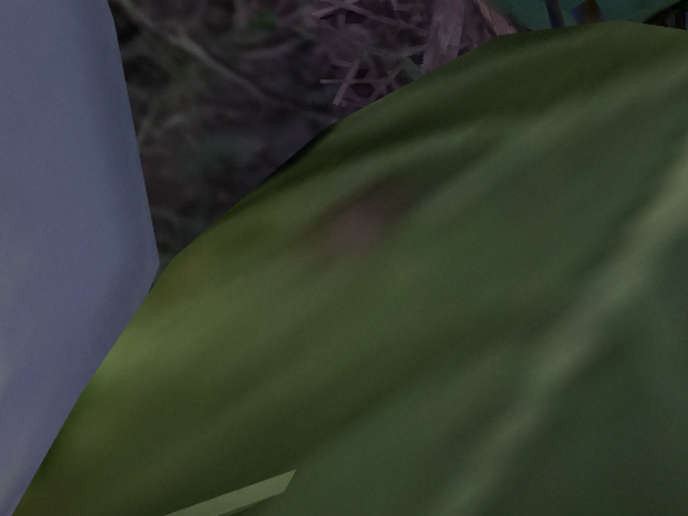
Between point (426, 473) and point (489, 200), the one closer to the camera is point (426, 473).
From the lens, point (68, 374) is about 196 mm away.
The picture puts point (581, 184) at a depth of 97 mm.
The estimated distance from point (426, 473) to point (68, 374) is 134 mm.
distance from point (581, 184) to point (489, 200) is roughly 12 mm
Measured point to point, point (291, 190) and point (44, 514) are 53 mm apart.
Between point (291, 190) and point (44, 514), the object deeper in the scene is point (291, 190).
